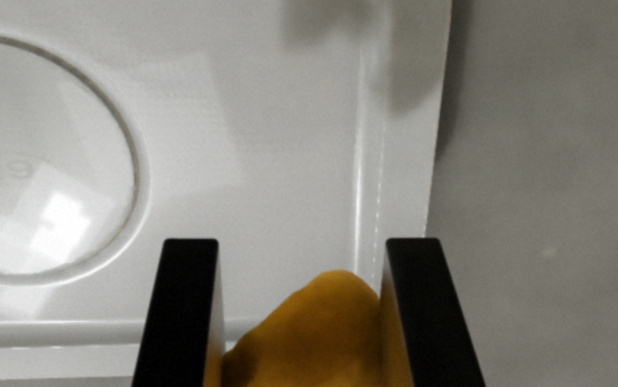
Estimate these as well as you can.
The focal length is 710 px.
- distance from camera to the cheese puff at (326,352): 86 millimetres.
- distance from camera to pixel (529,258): 186 millimetres.
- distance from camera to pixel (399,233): 138 millimetres.
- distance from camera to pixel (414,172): 131 millimetres.
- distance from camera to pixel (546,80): 158 millimetres.
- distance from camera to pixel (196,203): 134 millimetres.
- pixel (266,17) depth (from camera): 115 millimetres.
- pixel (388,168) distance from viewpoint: 130 millimetres.
